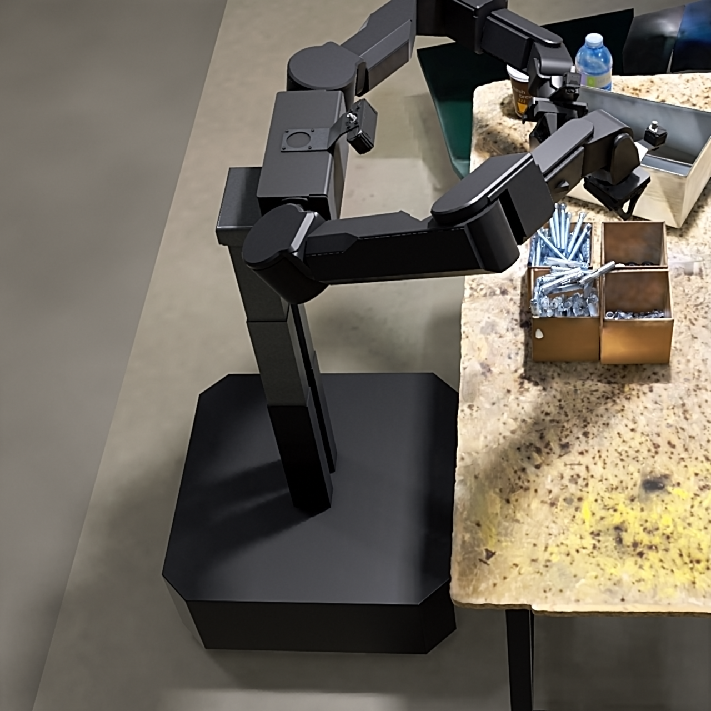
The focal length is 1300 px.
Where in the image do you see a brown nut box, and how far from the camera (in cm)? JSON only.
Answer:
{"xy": [634, 295], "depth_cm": 220.4}

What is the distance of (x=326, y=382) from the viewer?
9.877ft

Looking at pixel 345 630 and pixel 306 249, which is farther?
pixel 345 630

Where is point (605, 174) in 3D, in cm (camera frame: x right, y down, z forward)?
(37.3, -27.1, 194.3)

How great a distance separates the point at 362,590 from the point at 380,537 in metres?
0.13

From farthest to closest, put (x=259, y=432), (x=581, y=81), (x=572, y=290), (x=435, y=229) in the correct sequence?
(x=259, y=432), (x=581, y=81), (x=572, y=290), (x=435, y=229)

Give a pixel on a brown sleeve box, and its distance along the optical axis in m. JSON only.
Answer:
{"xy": [559, 344], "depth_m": 2.162}

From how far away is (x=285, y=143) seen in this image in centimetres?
209.8

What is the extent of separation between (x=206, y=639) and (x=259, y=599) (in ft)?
0.71

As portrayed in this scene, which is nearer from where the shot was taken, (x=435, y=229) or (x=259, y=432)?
(x=435, y=229)

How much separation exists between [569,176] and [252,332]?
74.3 centimetres

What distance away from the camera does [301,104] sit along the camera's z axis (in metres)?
2.16

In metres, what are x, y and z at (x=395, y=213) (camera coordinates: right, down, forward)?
(0.057, -0.203, 1.858)

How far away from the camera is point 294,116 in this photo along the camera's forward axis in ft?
7.03

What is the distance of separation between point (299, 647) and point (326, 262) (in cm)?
117.0

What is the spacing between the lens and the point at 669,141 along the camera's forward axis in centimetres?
245.5

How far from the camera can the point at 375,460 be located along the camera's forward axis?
2851 mm

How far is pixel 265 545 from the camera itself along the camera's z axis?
8.990 ft

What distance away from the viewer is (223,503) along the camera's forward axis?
2823 millimetres
